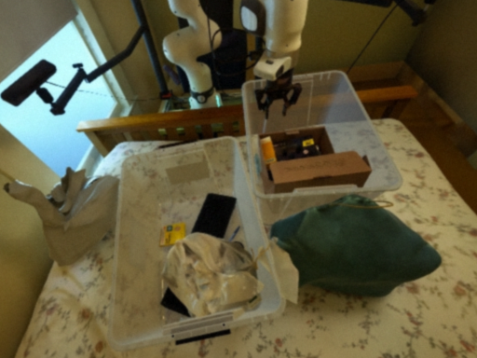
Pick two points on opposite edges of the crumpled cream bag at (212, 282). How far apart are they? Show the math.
True size ≈ 22.6 cm
Edges: (193, 233), (223, 310)
Size in the image = √((223 - 193)² + (310 - 233)²) = 83 px
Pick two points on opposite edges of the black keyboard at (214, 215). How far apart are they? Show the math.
True size ≈ 12.4 cm
Edges: (200, 210), (229, 221)
Size in the image = √((229 - 200)² + (221 - 210)²) = 31 px
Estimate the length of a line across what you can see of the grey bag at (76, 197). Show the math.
True size ≈ 26.0 cm
Edges: (42, 221), (110, 175)
Size in the image = √((110 - 42)² + (221 - 175)²) = 82 px
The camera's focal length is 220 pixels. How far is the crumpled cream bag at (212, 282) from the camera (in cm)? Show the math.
Distance from the camera = focal length · true size / size in the image = 220 · 22.6 / 83 = 59.9 cm
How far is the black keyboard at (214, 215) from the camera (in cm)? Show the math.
Distance from the camera = focal length · true size / size in the image = 220 · 12.4 / 31 = 88.0 cm
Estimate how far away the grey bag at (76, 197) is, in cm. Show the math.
Distance from the camera = focal length · true size / size in the image = 220 · 26.0 / 82 = 69.8 cm
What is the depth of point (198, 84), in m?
1.022
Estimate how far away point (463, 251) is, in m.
0.668
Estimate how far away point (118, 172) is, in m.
1.008
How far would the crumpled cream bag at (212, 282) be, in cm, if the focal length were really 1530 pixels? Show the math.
Distance from the camera = focal length · true size / size in the image = 1530 · 22.6 / 83 = 416.6 cm
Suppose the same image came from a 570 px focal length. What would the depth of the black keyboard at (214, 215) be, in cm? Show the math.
Distance from the camera = focal length · true size / size in the image = 570 · 12.4 / 31 = 228.0 cm
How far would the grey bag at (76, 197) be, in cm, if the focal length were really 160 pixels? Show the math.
Distance from the camera = focal length · true size / size in the image = 160 · 26.0 / 82 = 50.7 cm
